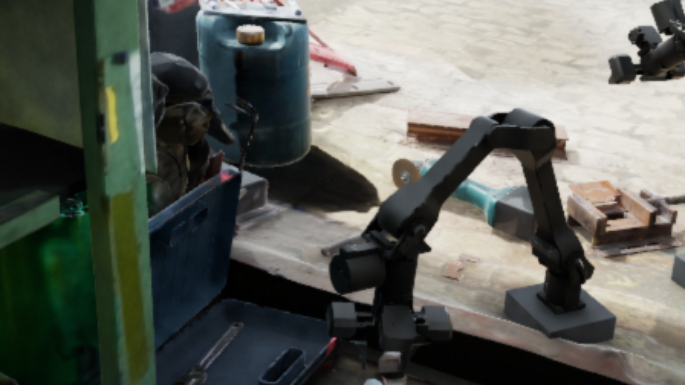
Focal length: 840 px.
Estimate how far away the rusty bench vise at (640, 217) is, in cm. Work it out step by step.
Physical size: about 13.2 cm
Edges: (638, 195), (643, 251)
Size in the image = sqrt((643 - 638)^2 + (251 - 195)^2) = 56 px
Depth = focal length * physical size / size in the image = 840 * 13.2 / 56 = 198.0 cm
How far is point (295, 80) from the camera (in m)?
2.03
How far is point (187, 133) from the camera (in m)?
1.48
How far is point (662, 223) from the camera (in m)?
1.86
